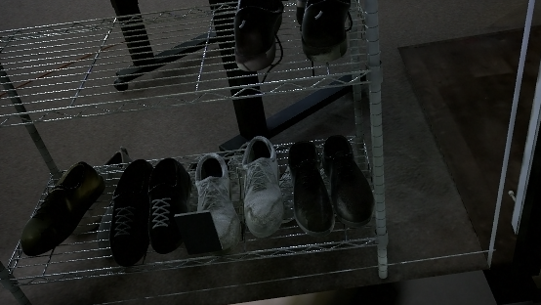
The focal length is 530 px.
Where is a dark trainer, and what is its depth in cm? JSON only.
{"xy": [177, 182], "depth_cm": 132.5}
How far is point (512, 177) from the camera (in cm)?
155.4
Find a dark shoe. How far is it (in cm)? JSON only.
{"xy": [56, 230], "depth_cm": 129.5}
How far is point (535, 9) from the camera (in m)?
2.352
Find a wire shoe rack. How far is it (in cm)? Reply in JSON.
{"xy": [372, 77], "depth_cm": 95.5}
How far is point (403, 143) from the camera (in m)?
1.722
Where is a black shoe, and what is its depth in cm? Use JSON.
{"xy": [259, 37], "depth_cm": 95.7}
